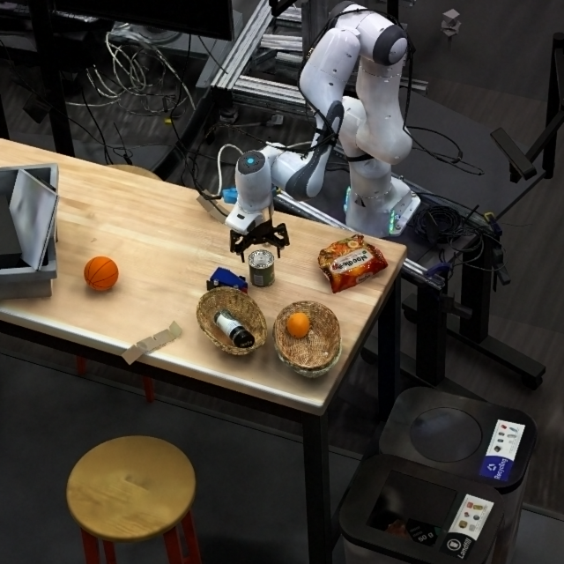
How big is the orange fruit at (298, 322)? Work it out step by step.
Physical size: about 6.0 cm
Opposite edges: (298, 313), (298, 337)
Size in the image = 337 - 313 = 24 px
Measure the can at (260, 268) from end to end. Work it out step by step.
Physical size: about 9.9 cm
Opposite edges: (260, 249), (262, 288)
Size in the image = sqrt((262 - 260)^2 + (288 - 249)^2) = 39 px
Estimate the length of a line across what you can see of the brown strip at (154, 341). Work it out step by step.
Physical size: about 16.2 cm
Opposite edges: (124, 358), (180, 327)
Size in the image = sqrt((180 - 124)^2 + (358 - 327)^2) = 64 px
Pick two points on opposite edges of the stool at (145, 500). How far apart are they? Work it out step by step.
Physical size: about 32.0 cm
Opposite edges: (67, 506), (194, 497)
Size in the image = sqrt((194 - 67)^2 + (506 - 497)^2) = 127 px
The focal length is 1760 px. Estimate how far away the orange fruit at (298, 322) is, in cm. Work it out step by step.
Distance = focal length * physical size / size in the image = 1760 * 6.0 / 24 = 440.0 cm
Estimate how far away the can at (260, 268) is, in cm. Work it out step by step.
Distance = focal length * physical size / size in the image = 1760 * 9.9 / 39 = 446.8 cm
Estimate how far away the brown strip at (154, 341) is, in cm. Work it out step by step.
Distance = focal length * physical size / size in the image = 1760 * 16.2 / 64 = 445.5 cm
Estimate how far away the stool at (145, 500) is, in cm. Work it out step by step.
Distance = focal length * physical size / size in the image = 1760 * 32.0 / 127 = 443.5 cm
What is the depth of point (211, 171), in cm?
637.1
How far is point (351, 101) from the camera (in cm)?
458.1
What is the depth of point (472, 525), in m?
4.519
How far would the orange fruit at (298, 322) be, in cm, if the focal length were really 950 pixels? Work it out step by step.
Distance = focal length * physical size / size in the image = 950 * 6.0 / 24 = 237.5 cm
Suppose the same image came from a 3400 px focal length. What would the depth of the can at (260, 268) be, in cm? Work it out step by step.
Distance = focal length * physical size / size in the image = 3400 * 9.9 / 39 = 863.1 cm
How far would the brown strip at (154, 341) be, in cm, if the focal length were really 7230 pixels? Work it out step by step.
Distance = focal length * physical size / size in the image = 7230 * 16.2 / 64 = 1830.1 cm
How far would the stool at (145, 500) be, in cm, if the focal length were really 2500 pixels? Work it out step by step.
Distance = focal length * physical size / size in the image = 2500 * 32.0 / 127 = 629.9 cm
